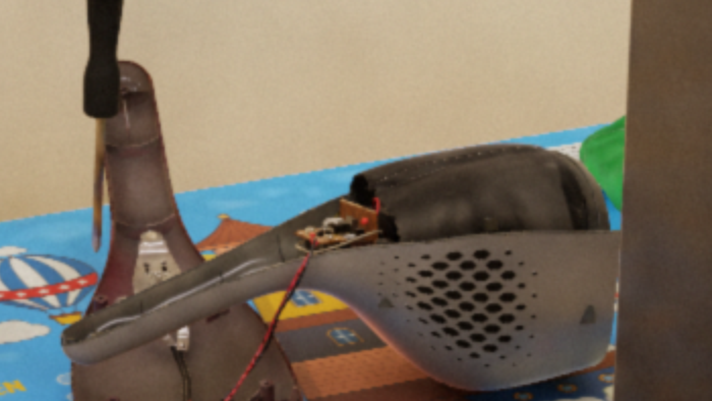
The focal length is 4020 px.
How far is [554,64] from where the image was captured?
96.20 inches

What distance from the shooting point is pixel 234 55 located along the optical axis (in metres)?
2.353

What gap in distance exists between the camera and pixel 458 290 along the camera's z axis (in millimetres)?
1979

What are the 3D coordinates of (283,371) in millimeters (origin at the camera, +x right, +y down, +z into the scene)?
(-36, 85, 1989)

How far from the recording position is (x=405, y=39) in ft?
7.859

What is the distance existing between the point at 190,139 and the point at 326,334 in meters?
0.297

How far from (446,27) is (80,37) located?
0.764 ft

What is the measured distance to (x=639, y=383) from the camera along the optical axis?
1577mm

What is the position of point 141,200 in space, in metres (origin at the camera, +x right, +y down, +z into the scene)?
(-0.112, 0.000, 2.100)

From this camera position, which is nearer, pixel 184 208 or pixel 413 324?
pixel 413 324

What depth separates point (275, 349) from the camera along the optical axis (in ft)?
6.572

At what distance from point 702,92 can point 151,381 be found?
1.950 ft

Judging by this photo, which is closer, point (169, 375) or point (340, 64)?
point (169, 375)

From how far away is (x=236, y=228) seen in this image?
2.223 meters

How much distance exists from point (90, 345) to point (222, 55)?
1.429ft

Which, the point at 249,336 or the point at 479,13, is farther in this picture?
the point at 479,13

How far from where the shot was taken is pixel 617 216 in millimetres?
2248
